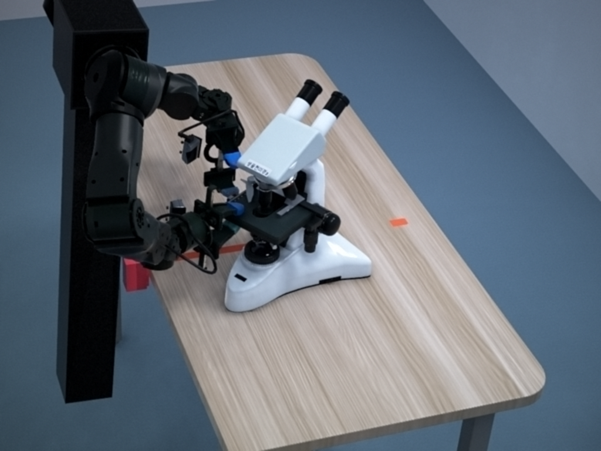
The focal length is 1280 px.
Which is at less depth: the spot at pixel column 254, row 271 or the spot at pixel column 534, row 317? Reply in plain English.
The spot at pixel column 254, row 271 is closest.

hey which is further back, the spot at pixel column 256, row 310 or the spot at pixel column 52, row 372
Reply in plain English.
The spot at pixel column 52, row 372 is further.

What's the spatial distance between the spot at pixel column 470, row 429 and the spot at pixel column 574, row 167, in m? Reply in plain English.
I get 1.90 meters.

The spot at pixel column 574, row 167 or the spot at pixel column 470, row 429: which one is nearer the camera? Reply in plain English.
Looks like the spot at pixel column 470, row 429.

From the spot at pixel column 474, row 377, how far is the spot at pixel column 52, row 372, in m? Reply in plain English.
1.35 meters or so.

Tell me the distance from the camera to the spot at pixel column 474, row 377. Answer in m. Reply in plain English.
I'd estimate 2.16 meters.

